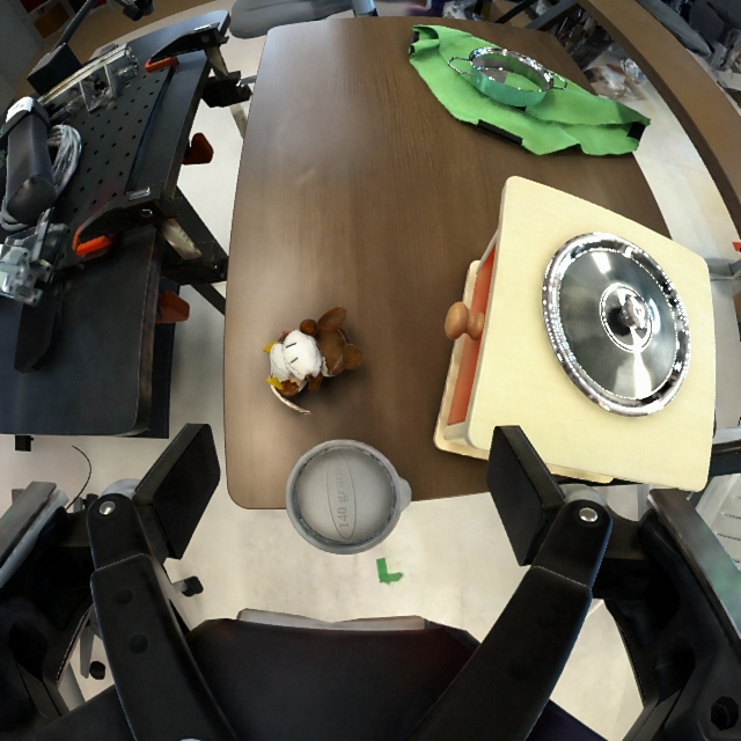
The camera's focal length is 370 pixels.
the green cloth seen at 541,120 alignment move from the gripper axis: Right by 19.5 cm, up by 20.2 cm.
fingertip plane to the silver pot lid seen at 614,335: 4.3 cm.
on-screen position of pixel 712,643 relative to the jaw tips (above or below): Below.
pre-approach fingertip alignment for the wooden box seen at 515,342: Right by 7.0 cm, up by 1.7 cm.
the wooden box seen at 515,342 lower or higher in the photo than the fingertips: Higher.
